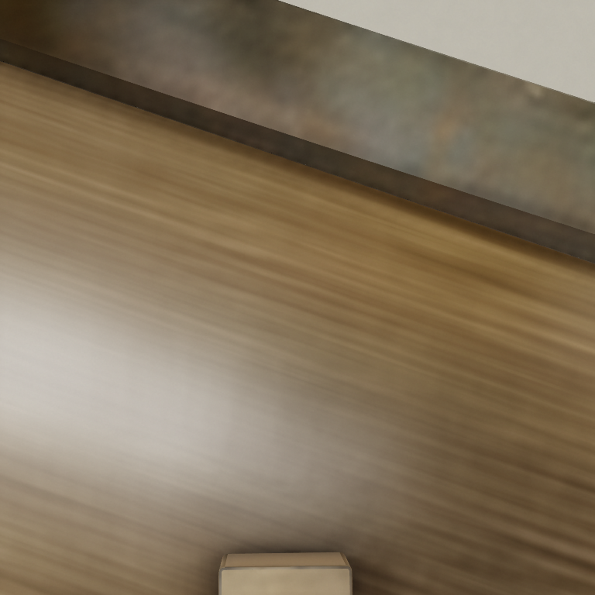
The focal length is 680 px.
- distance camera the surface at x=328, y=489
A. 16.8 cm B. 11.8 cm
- A. 16.8 cm
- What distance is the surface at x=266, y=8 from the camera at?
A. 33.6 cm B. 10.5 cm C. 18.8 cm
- C. 18.8 cm
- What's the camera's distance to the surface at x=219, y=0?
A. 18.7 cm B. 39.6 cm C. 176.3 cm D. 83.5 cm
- A. 18.7 cm
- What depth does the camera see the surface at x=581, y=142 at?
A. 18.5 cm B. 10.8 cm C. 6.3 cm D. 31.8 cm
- A. 18.5 cm
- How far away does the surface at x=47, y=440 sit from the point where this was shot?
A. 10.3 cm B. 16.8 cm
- B. 16.8 cm
